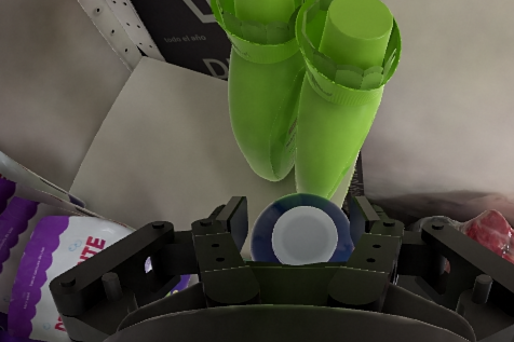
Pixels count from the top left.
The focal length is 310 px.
**Question:** Move the jaws to point at the spot at column 26, row 205: how far each way?
**Answer:** Left: 27.5 centimetres, down: 3.6 centimetres.

**Question:** would 4 centimetres of forward travel leave the gripper short of the green softener bottle located at column 315, row 173
Answer yes or no.
**Answer:** Yes.

**Question:** Please find the distance between the spot at column 68, row 29 and the gripper's fingertips.
**Answer:** 42.0 centimetres.

**Question:** The green softener bottle located at column 315, row 173 — how much sideways and how much up or down to line up?
**Answer:** Right: 1.3 centimetres, up: 0.2 centimetres.

**Question:** The spot at column 26, row 205 is how far from the camera?
**Answer:** 22.0 centimetres.

